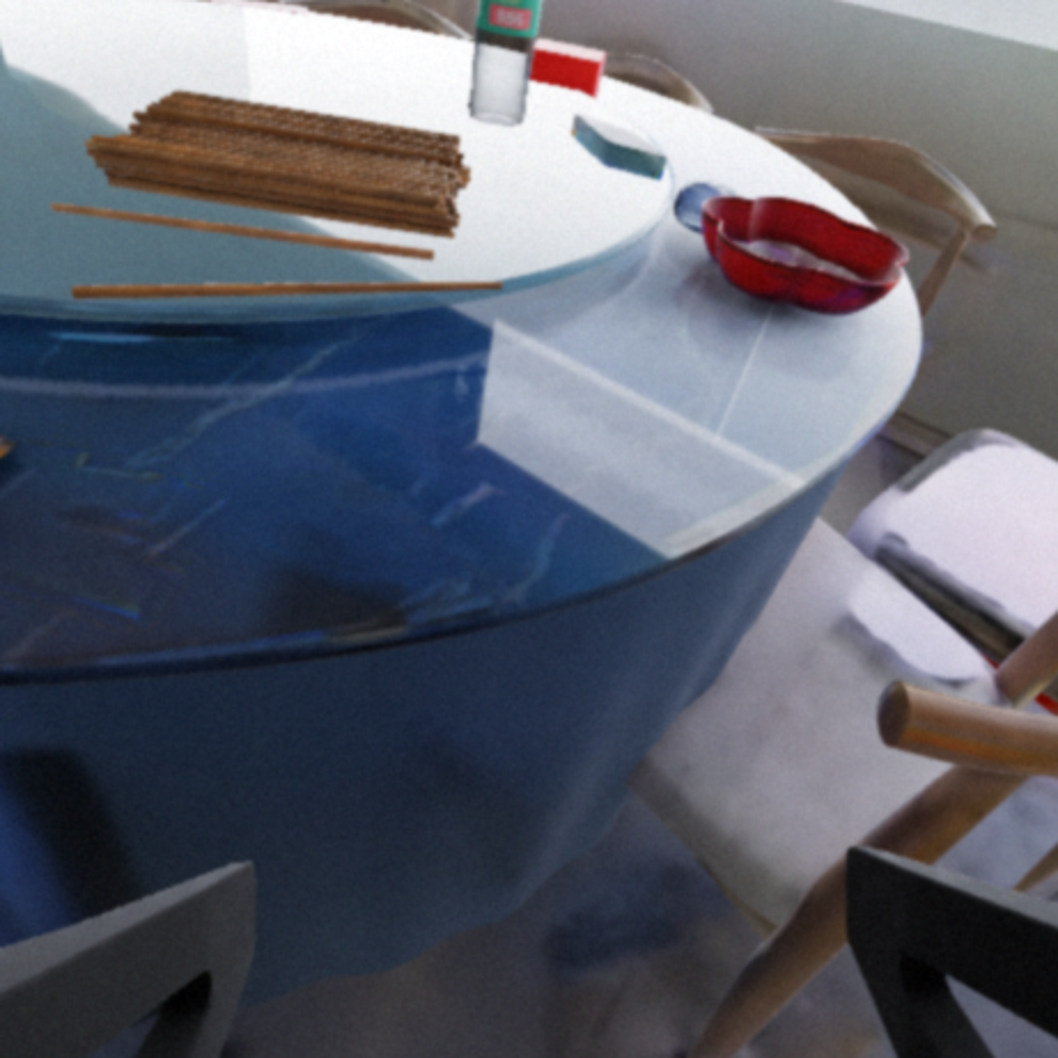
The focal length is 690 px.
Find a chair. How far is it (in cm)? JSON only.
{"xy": [859, 680], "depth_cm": 70.3}
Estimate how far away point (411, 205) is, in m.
0.50
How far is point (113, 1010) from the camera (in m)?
0.07
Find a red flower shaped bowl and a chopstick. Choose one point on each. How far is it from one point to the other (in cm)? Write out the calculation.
Red flower shaped bowl: at (806, 242), depth ≈ 67.9 cm
Chopstick: at (428, 255), depth ≈ 47.9 cm
Difference across the image ≈ 35.4 cm
Depth difference = 67.9 - 47.9 = 20.0 cm
Distance = √(difference across the image² + depth difference²) = √(35.4² + 20.0²) = 40.7 cm
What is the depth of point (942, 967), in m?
0.08
